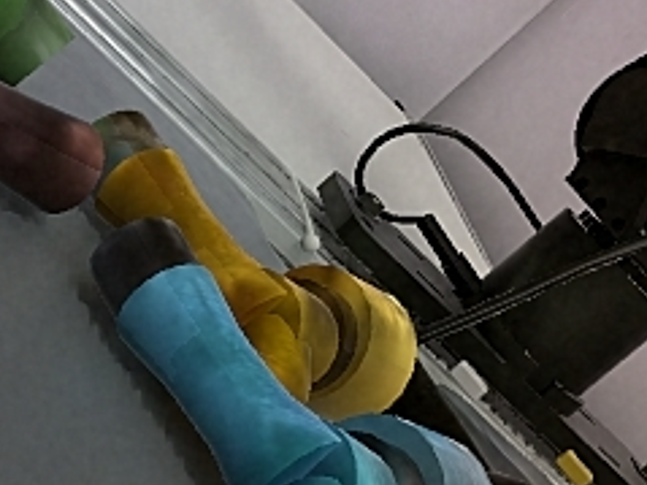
Depth to the light blue bent tube seen at 293,472, please. Roughly is fine. Use a full sentence.
The photo places the light blue bent tube seen at 293,472 at a depth of 30 centimeters.
From the camera, how far is the spot at pixel 234,453? Roughly is fine. Use a full sentence.
The distance between the lens and the spot at pixel 234,453 is 31 centimeters.
What depth does the camera see the spot at pixel 128,215 at? Roughly is fine. Use a full sentence.
Judging by eye, the spot at pixel 128,215 is 37 centimeters from the camera.
what is distance of the spot at pixel 63,188 to the camera
Roughly is fine. Use a full sentence.
The distance between the lens and the spot at pixel 63,188 is 34 centimeters.
Please estimate how far the spot at pixel 577,310 lies from the light blue bent tube seen at 293,472. Roughly is fine. Use a full sentence.
Measured in 3D, the distance from the spot at pixel 577,310 to the light blue bent tube seen at 293,472 is 32 centimeters.
